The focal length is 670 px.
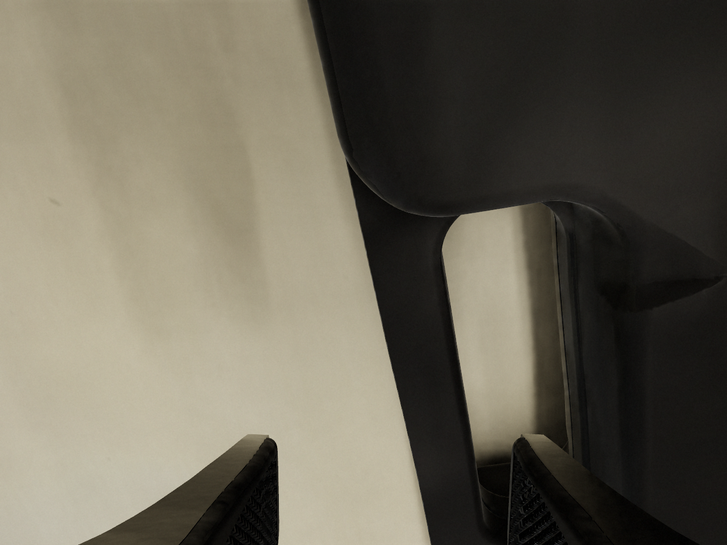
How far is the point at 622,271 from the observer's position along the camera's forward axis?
0.357 feet

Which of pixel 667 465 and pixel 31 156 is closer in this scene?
pixel 667 465

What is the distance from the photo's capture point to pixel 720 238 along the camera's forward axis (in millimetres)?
99

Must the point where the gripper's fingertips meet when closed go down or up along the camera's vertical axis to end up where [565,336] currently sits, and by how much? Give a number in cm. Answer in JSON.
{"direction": "up", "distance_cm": 2.5}

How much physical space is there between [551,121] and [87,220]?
11.9 cm

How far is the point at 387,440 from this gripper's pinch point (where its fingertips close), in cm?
7.7

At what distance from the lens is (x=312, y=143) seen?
0.154 metres

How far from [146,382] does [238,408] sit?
0.026 meters

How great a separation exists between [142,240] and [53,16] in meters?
0.054

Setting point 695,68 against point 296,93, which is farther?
point 296,93

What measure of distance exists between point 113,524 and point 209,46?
0.512ft

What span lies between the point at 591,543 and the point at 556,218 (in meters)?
0.067

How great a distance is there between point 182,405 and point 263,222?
6.4 cm

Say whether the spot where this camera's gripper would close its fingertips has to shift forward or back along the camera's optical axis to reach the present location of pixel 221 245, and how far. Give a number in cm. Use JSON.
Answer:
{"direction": "forward", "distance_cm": 4.7}

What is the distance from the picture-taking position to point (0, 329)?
0.181 metres

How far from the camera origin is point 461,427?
0.473ft

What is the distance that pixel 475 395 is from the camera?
0.188 metres

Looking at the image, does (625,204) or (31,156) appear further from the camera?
(31,156)

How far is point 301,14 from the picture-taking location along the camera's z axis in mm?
141

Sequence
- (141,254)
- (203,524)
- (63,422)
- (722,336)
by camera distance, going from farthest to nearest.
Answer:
(63,422)
(141,254)
(722,336)
(203,524)

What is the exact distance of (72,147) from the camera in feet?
0.512

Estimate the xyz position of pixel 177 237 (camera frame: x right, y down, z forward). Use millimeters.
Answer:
(-46, -9, 167)

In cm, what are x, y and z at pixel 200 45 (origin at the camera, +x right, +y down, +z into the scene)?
(-3.5, -4.9, 14.4)

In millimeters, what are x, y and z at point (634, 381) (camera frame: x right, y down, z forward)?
(46, 19, 114)

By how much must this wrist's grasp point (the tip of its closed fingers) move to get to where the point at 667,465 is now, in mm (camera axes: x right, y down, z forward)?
(49, -3, 1)

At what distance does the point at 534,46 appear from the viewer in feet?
0.287

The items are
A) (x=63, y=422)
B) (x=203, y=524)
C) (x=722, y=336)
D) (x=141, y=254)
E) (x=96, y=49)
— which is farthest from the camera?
(x=63, y=422)
